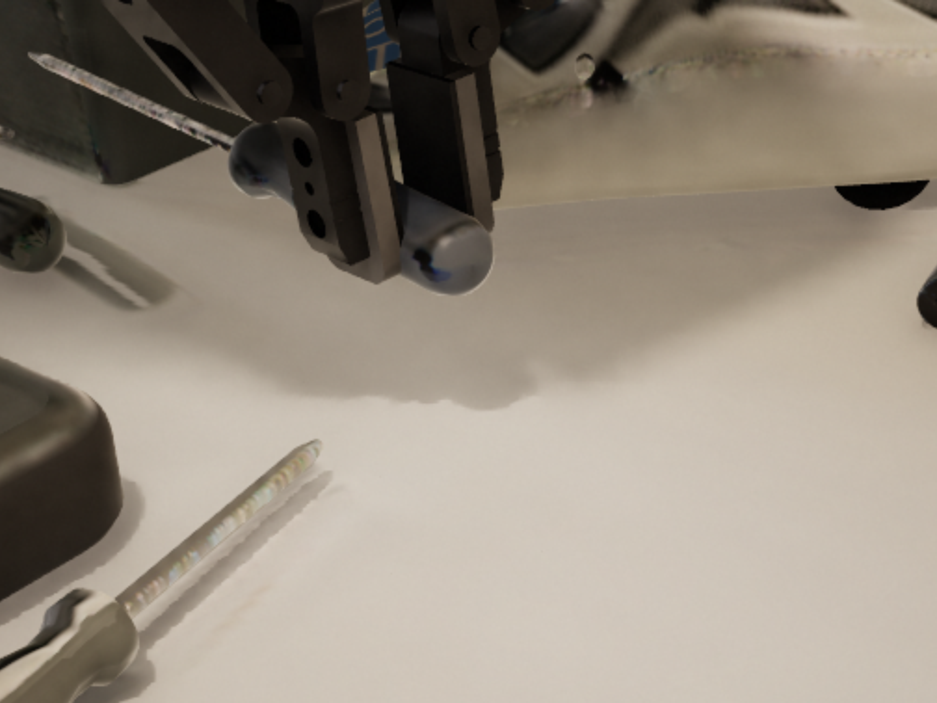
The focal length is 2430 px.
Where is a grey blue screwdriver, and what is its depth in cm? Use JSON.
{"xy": [458, 244], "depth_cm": 49.5}
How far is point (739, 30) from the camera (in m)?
0.574
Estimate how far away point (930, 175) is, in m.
0.588
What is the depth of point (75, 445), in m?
0.478
